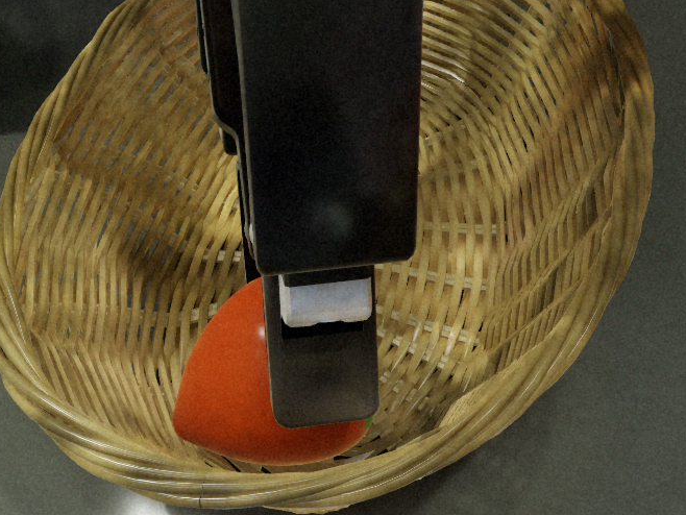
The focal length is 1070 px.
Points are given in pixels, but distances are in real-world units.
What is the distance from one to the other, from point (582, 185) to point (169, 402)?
0.400 feet

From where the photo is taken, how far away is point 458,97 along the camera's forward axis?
36.2 centimetres

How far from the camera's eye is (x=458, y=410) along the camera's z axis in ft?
0.845

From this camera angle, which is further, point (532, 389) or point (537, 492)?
point (537, 492)

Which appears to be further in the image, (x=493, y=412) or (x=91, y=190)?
(x=91, y=190)

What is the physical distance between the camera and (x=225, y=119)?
19.6cm

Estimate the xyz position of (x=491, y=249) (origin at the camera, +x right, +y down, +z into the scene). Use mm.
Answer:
(43, -2, 314)

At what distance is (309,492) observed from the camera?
7.91 inches

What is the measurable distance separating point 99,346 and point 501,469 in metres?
0.105

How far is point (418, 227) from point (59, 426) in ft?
0.457

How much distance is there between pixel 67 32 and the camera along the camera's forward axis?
0.423 metres

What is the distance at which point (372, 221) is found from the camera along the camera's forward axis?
176mm

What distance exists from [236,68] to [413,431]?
0.377ft

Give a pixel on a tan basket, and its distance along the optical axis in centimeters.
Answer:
(524,342), 25.0 centimeters

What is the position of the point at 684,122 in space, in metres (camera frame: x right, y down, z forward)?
(0.113, -0.045, 0.356)

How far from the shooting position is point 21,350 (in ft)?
0.756

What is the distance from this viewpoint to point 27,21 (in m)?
0.432
